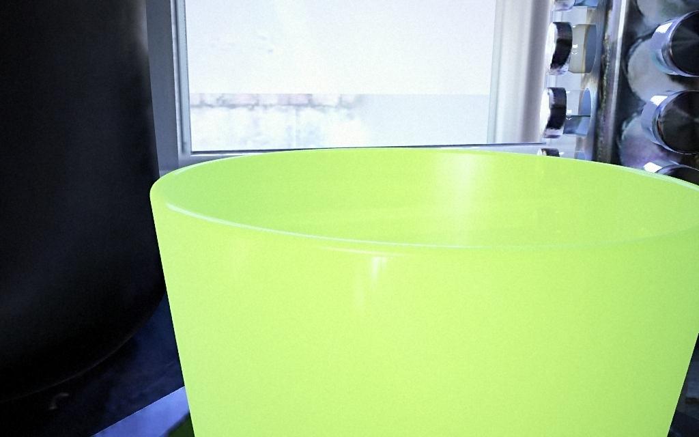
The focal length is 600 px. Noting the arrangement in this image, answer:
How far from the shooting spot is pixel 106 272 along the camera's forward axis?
373mm

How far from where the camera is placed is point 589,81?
0.54 meters

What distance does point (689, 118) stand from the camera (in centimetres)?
44.1

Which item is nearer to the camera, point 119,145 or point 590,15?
point 119,145

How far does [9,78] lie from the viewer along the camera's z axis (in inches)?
13.65

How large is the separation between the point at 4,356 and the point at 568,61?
479 millimetres

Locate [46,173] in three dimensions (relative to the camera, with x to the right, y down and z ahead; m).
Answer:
(-0.176, -0.026, 0.349)

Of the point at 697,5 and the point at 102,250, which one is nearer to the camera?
the point at 102,250

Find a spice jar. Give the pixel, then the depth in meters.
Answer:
(589, 34), 0.516 meters

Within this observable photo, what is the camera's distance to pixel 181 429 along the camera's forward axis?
0.09 m

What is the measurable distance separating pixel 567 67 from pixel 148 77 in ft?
1.16

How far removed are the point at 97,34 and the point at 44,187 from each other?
99 millimetres

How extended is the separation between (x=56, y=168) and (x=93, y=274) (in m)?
0.07

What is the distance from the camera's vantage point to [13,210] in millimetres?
344

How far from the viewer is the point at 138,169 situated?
37.3 centimetres

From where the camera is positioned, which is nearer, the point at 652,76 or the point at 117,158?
the point at 117,158

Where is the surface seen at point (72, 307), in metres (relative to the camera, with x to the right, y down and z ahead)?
(-0.169, 0.054, 0.365)

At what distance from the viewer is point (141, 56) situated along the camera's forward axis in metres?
0.38
